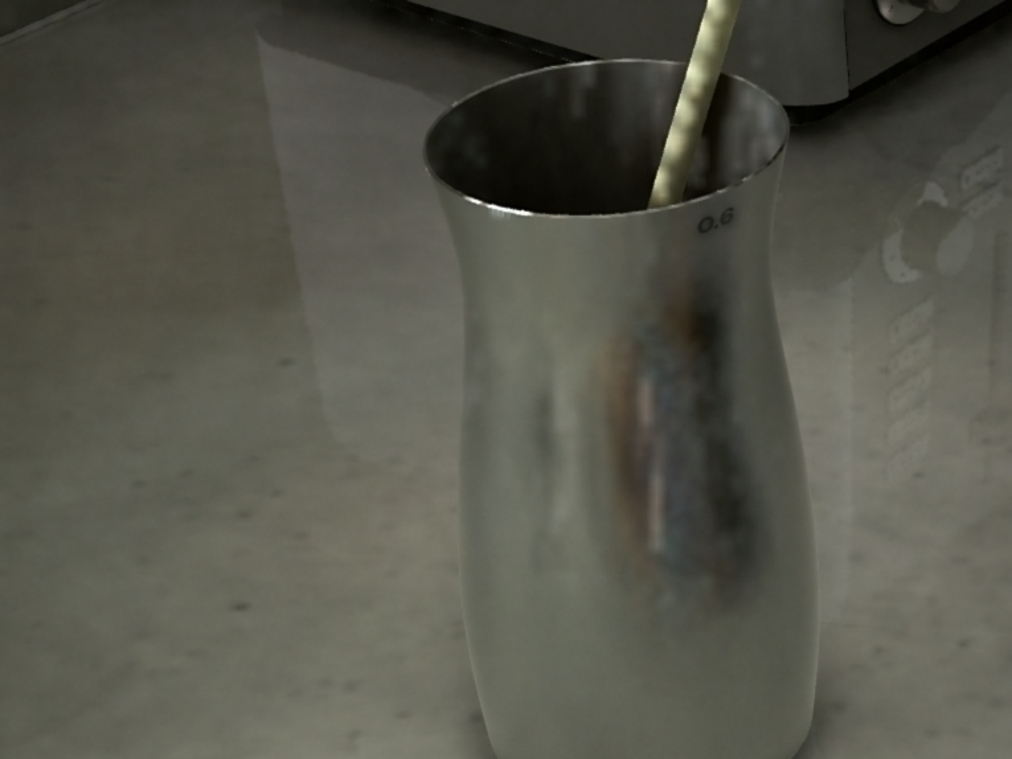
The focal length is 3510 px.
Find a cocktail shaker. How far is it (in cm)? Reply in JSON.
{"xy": [626, 679], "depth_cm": 80.2}
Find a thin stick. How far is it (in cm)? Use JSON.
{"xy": [692, 109], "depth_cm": 80.1}
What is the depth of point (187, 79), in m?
1.216
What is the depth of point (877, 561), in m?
0.921
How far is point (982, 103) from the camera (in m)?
1.161
